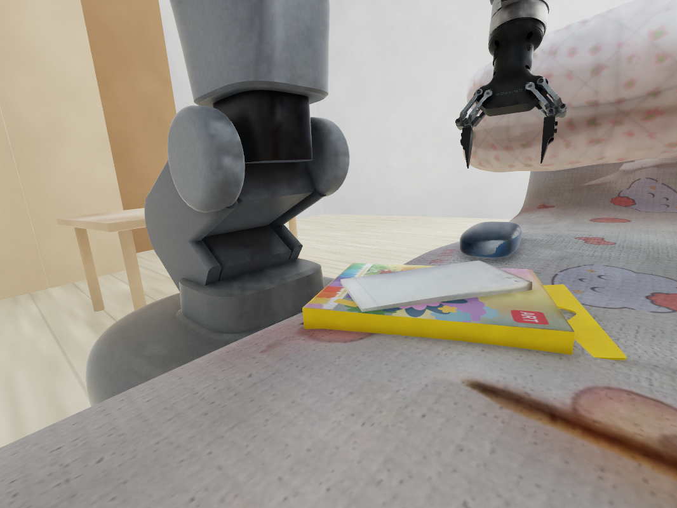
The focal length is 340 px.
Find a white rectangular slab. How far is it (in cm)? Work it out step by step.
Location: (486, 284)
Opposite edges: (350, 295), (513, 274)
Size in the image = √((513 − 350)² + (295 − 274)²) = 164 px
Real size ≈ 13.4 cm
Distance = focal length × real size / size in the image = 340 × 13.4 / 164 = 27.8 cm
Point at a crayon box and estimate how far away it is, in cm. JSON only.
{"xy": [502, 317], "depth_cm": 21.3}
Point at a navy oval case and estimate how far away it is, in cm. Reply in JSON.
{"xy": [510, 238], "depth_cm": 39.3}
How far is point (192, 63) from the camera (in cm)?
47.8
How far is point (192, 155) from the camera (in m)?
0.439
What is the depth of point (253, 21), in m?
0.409
